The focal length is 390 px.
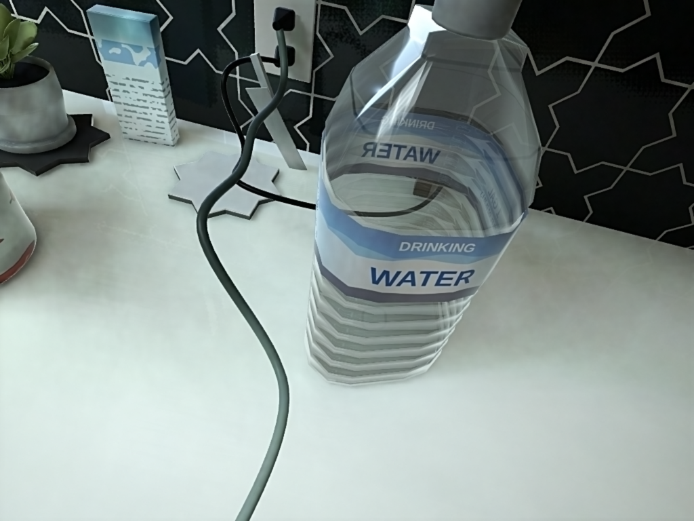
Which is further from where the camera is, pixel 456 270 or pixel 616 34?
pixel 616 34

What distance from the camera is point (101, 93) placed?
2.007ft

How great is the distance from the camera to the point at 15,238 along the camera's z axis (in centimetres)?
37.8

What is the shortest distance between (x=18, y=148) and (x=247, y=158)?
322mm

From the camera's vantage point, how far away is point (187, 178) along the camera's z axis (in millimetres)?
509

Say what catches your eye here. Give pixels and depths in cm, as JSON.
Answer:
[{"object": "large clear water bottle", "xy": [418, 252], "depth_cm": 23.0}, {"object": "black star tile", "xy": [89, 140], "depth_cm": 53.2}, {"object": "slim carton", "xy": [138, 120], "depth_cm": 53.5}]

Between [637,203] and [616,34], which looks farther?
[637,203]

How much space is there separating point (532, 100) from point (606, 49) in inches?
3.32

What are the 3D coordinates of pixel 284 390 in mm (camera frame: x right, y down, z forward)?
(-54, 112, 341)

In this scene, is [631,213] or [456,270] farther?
[631,213]

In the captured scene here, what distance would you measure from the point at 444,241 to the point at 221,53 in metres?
0.458

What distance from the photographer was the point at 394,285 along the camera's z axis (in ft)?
0.821

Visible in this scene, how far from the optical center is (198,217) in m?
0.340

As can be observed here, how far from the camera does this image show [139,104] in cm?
51.7

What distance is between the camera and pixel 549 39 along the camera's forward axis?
43.2 centimetres

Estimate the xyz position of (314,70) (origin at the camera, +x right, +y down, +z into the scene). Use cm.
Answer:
(-4.3, -24.8, 51.4)

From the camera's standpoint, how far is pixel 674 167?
0.500m

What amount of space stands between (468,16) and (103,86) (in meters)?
0.615
